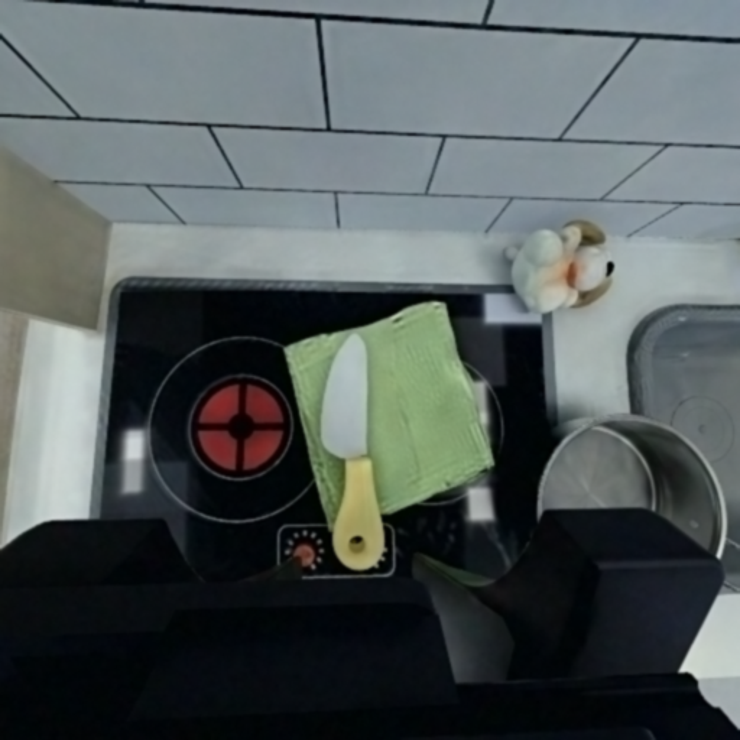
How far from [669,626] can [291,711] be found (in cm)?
5.4

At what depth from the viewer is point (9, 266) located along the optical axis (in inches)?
5.33

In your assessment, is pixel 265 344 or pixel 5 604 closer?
pixel 5 604

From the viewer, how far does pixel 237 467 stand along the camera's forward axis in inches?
6.85

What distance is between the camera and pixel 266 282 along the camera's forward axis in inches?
7.27

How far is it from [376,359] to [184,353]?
4.58 inches

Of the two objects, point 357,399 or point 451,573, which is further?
point 357,399

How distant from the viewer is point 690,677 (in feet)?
0.11

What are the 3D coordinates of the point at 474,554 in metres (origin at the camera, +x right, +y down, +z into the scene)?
(0.062, 0.109, 0.175)

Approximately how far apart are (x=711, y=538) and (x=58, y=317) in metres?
0.36

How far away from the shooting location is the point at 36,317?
0.493ft

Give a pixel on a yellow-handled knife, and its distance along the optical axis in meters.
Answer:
(343,377), 0.170 meters

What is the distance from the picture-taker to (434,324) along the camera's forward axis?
0.18 meters

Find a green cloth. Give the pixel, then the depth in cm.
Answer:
[424,416], 17.4 cm

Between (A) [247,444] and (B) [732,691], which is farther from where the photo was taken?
(B) [732,691]

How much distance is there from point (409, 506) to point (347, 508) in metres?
0.04

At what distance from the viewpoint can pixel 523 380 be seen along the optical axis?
186 mm

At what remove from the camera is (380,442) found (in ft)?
0.56

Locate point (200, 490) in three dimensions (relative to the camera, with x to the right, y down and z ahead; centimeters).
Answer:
(-9.9, 7.0, 17.2)
